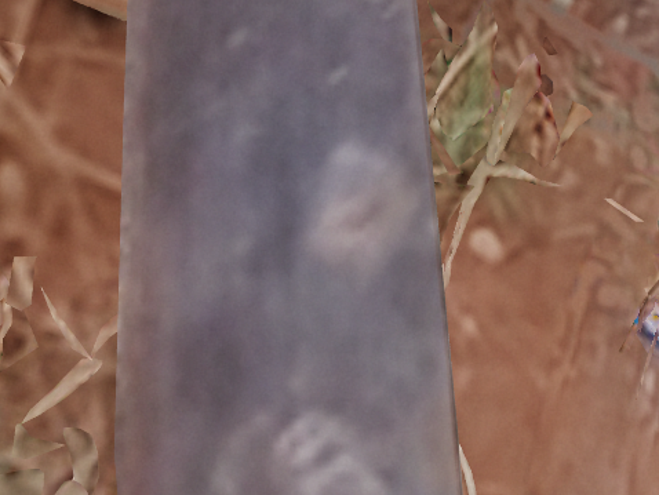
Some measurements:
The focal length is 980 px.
The scene depth at the surface at [166, 128] is 12.0 centimeters.
Relative to the camera, the surface at [444, 133] sits at a depth of 31.7 centimeters.
The surface at [270, 458] sits 10.0 centimeters from the camera.
